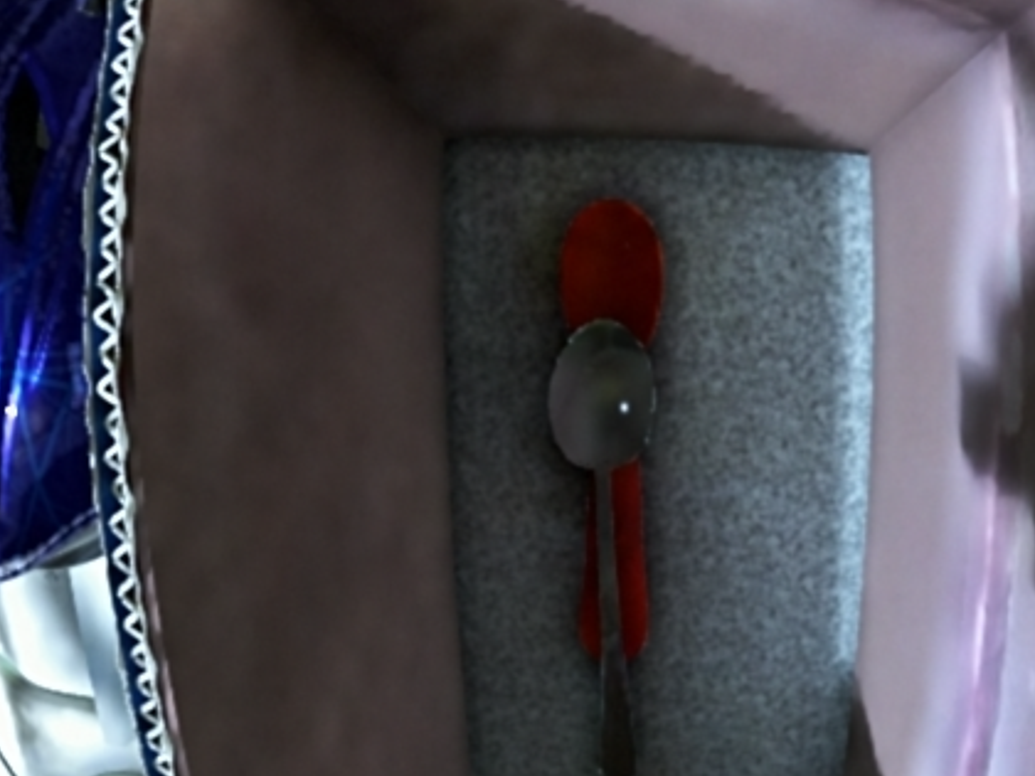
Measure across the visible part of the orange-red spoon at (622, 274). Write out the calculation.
Real size ≈ 3.4 cm
Opposite edges: (560, 274), (662, 274)
Apparent size = 662 − 560 = 102 px
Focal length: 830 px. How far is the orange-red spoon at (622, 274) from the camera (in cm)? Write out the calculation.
Distance from the camera = focal length × real size ÷ apparent size = 830 × 3.4 ÷ 102 = 27.7 cm
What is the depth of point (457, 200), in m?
0.28
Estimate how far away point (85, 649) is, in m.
0.35
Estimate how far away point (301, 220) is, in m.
0.16
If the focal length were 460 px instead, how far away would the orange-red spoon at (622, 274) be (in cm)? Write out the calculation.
Distance from the camera = focal length × real size ÷ apparent size = 460 × 3.4 ÷ 102 = 15.3 cm
